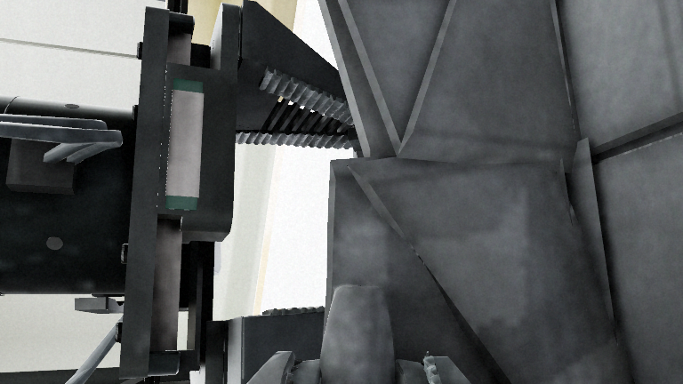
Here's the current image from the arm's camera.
Need depth of the surface at (129, 204) from the camera.
a. 58.1 centimeters
b. 28.7 centimeters
c. 14.2 centimeters
d. 7.0 centimeters
Answer: c. 14.2 centimeters
Quick one: depth of the surface at (574, 347)?
a. 2.6 centimeters
b. 12.2 centimeters
c. 7.3 centimeters
d. 4.4 centimeters
Answer: b. 12.2 centimeters
what is distance of the surface at (239, 23) to the camera
a. 16.1 centimeters
b. 23.1 centimeters
c. 47.2 centimeters
d. 33.0 centimeters
Answer: a. 16.1 centimeters
Camera distance of the surface at (185, 346)?
a. 865.2 centimeters
b. 401.4 centimeters
c. 186.3 centimeters
Answer: c. 186.3 centimeters
depth of the surface at (402, 325)
a. 6.5 centimeters
b. 18.7 centimeters
c. 11.0 centimeters
d. 31.8 centimeters
Answer: c. 11.0 centimeters
Where along the depth axis is the surface at (88, 196), counting from the camera?
a. 25.7 centimeters
b. 47.6 centimeters
c. 88.2 centimeters
d. 13.9 centimeters
Answer: d. 13.9 centimeters
Could you estimate how far the surface at (392, 354) is from the camera?
a. 22.6 centimeters
b. 9.4 centimeters
c. 14.6 centimeters
Answer: b. 9.4 centimeters
